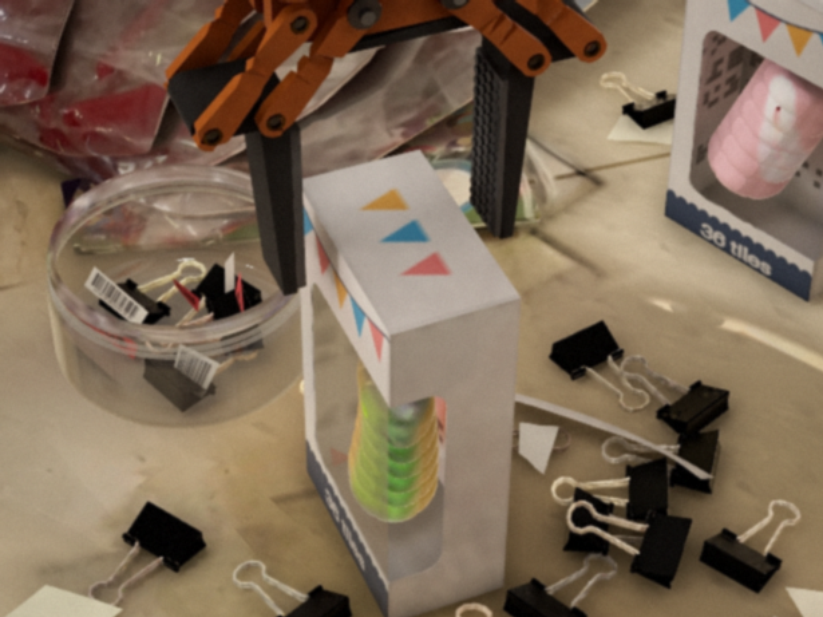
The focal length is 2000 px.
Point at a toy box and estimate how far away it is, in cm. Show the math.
Location: (435, 527)
Edge pixels: (404, 152), (422, 612)
Span in pixels = √((422 - 404)² + (612 - 152)²) = 460 px
Physical span ≈ 16.0 cm
Distance from the camera = focal length × physical span / span in pixels = 2000 × 16.0 / 460 = 69.6 cm
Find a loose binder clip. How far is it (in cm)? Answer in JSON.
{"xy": [171, 530], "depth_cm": 71.4}
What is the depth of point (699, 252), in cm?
85.0
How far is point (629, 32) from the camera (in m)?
0.96
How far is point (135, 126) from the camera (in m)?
0.82
